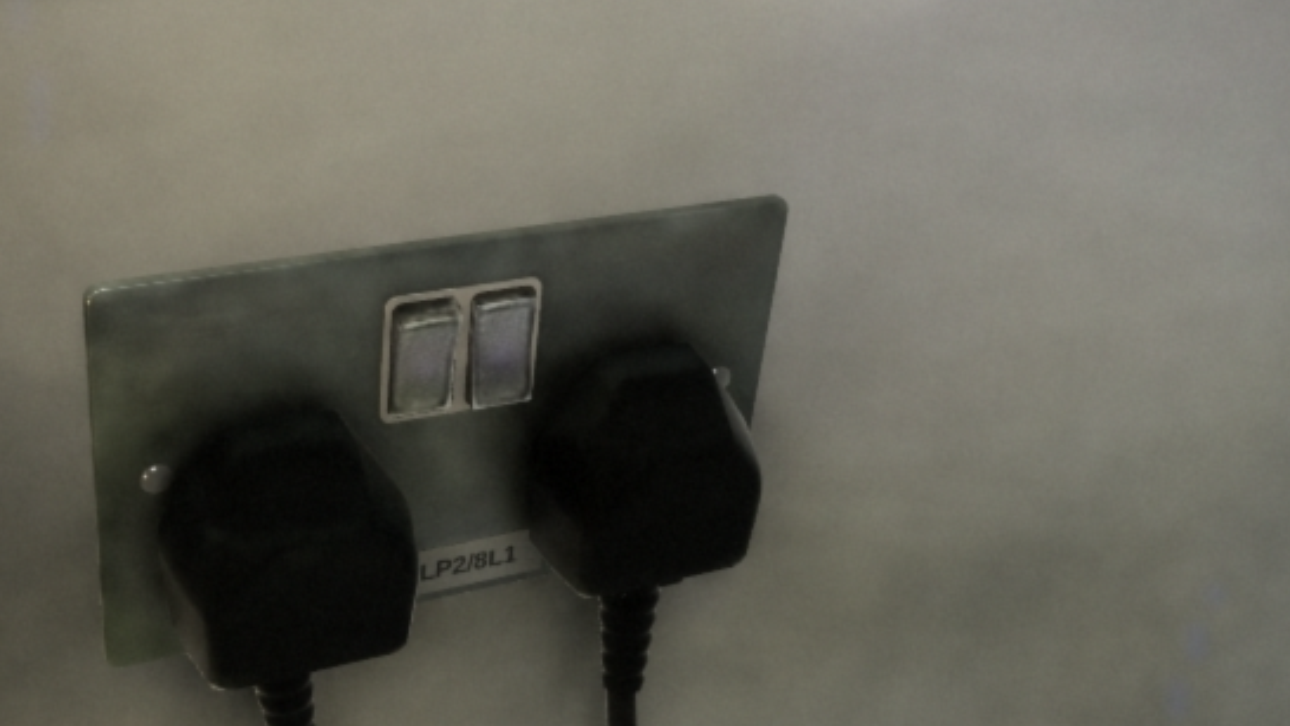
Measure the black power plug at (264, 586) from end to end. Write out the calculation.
Physical size ~ 5.1 cm
Endpoints: (194, 660), (383, 465)
Size in the image = sqrt((383 - 194)**2 + (660 - 465)**2) = 272 px
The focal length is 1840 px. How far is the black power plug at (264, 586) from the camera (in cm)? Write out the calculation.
Depth = focal length * physical size / size in the image = 1840 * 5.1 / 272 = 34.5 cm
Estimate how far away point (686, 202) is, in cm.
36.9
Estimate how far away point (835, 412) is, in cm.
42.2
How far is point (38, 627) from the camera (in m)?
0.35
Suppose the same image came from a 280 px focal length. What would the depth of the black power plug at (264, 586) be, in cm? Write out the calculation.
Depth = focal length * physical size / size in the image = 280 * 5.1 / 272 = 5.2 cm
